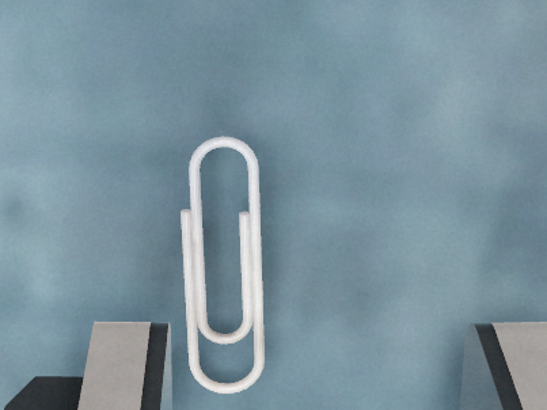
> what depth is the white paperclip located at (193,278) at
Answer in a sentence.
The z-distance from the camera to the white paperclip located at (193,278) is 6.3 inches.
> i need the depth for point (240,12)
Answer in a sentence.
The camera sees point (240,12) at a depth of 5.9 inches.
> For this image, determine the depth of point (430,6). Answer in a sentence.
By my estimate, point (430,6) is 6.0 inches from the camera.
> Is the camera more than 10 inches away from point (8,223)? Reply YES or NO.
NO
> Next: point (111,382) or point (515,253), which is closer to the camera? Answer in a sentence.
Of the two, point (111,382) and point (515,253), the one nearest the camera is point (111,382).
